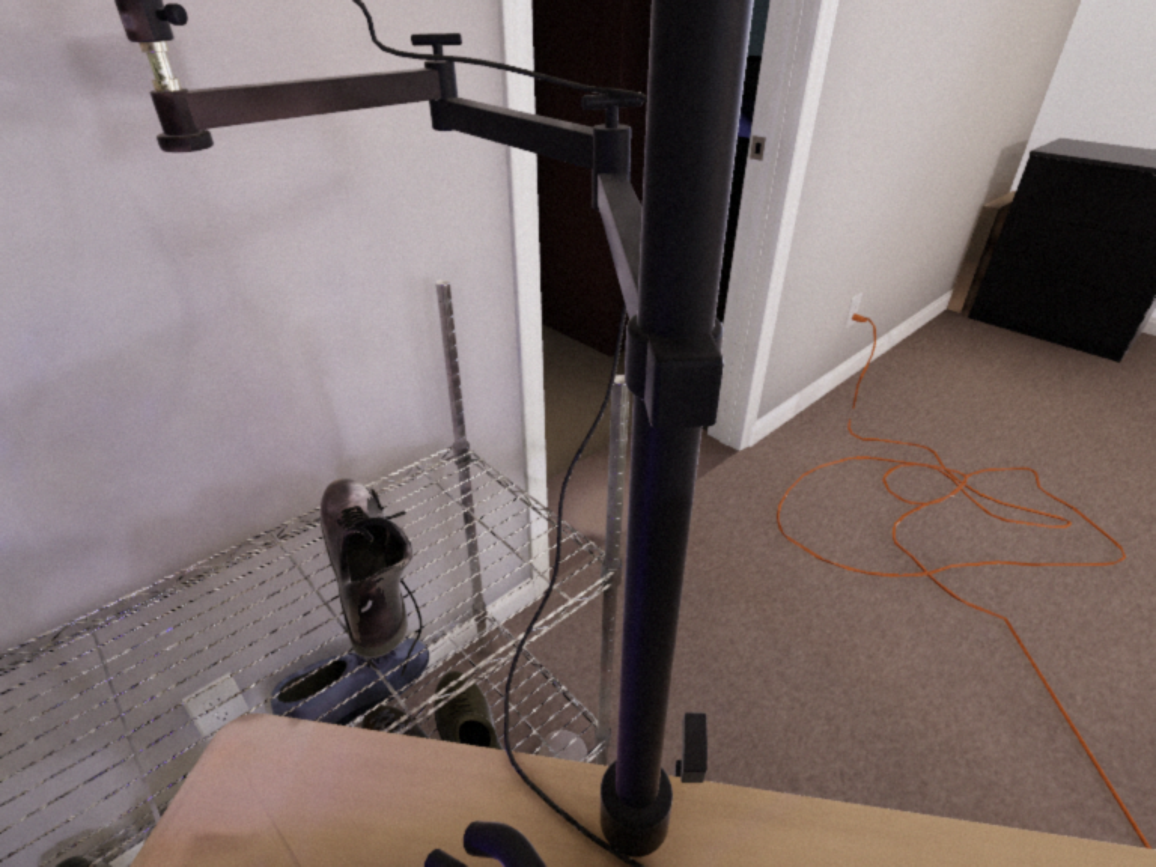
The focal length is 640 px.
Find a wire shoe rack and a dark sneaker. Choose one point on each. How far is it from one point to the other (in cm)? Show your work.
Wire shoe rack: at (452, 377), depth ≈ 104.4 cm
Dark sneaker: at (371, 602), depth ≈ 73.2 cm
Difference across the image ≈ 28.6 cm
Depth difference = 104.4 - 73.2 = 31.2 cm
Total distance = √(difference across the image² + depth difference²) = √(28.6² + 31.2²) = 42.3 cm
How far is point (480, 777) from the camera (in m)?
0.479
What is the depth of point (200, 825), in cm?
45.3
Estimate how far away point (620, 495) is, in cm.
82.3
